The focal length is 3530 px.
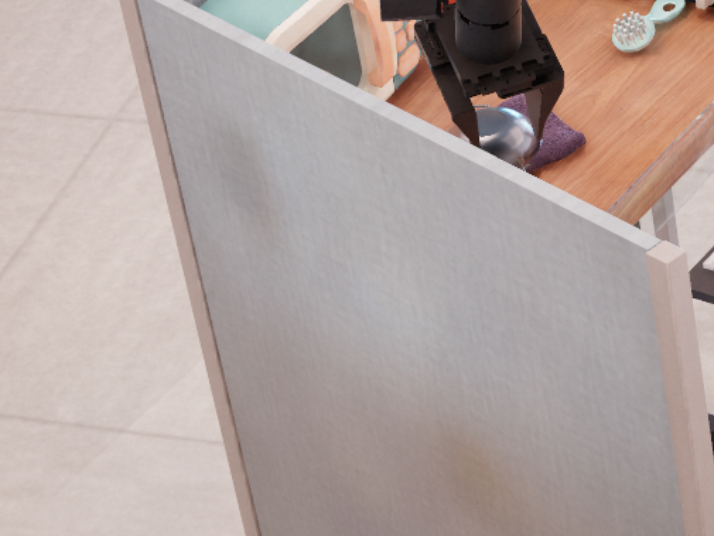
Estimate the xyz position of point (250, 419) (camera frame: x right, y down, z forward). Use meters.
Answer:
(-0.102, 0.146, 3.408)

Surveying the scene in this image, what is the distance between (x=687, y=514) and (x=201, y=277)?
664 mm

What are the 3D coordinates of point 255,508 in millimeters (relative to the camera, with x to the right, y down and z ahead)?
(-101, 238, 3504)

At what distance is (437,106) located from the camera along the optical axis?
10.749 feet

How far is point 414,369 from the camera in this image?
310.0 cm

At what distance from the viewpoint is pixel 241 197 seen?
319.2 centimetres

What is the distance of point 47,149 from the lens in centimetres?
465.8

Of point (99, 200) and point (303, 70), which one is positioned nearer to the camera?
point (303, 70)

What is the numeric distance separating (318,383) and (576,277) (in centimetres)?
50.2

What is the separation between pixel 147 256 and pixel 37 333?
185mm

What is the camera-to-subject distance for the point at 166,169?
3271 mm

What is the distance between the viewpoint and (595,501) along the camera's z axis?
2969 mm

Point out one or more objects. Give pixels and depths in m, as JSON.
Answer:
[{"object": "mint green brush", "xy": [632, 30], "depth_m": 3.284}, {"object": "purple towel", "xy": [556, 137], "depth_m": 3.181}]

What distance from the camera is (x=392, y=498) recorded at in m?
3.259

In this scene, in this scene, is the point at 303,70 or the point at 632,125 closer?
the point at 303,70

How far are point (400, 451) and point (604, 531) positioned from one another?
0.280 meters

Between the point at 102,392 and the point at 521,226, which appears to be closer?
the point at 521,226

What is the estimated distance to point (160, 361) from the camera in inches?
166.93
